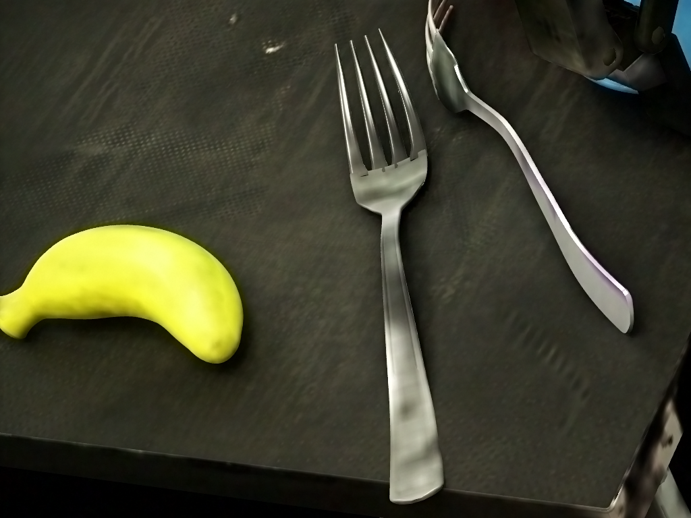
Relative to the camera, the yellow banana near column 134, row 272 sits at a depth of 76.3 cm.
The silver fork near column 406, row 378 and the silver utensil near column 605, row 287 are 6.5 cm apart.
Comparing the point at column 36, row 196 and the point at column 676, row 406, the smaller distance from the camera belongs to the point at column 676, row 406.
Compared with the point at column 509, row 354, the point at column 171, row 108 is farther from the lens by 15.5 cm.
The estimated depth of the point at column 411, row 376 from the camera is 72.1 cm.
The silver fork near column 406, row 378 is at a depth of 72.1 cm.
